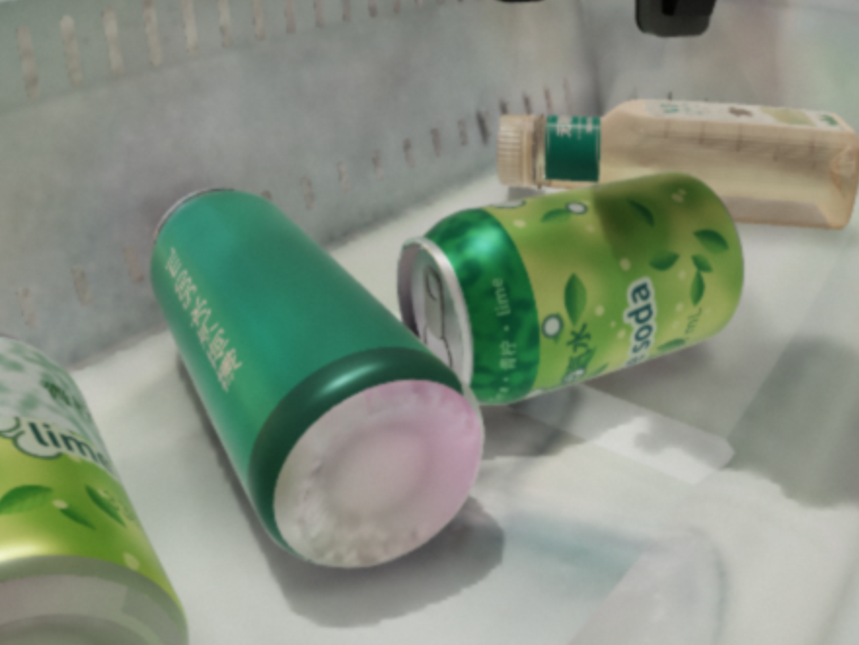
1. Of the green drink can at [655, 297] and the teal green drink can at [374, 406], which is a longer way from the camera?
The green drink can.
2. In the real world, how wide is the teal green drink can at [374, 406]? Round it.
6 centimeters.
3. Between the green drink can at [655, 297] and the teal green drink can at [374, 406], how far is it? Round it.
11 centimeters.
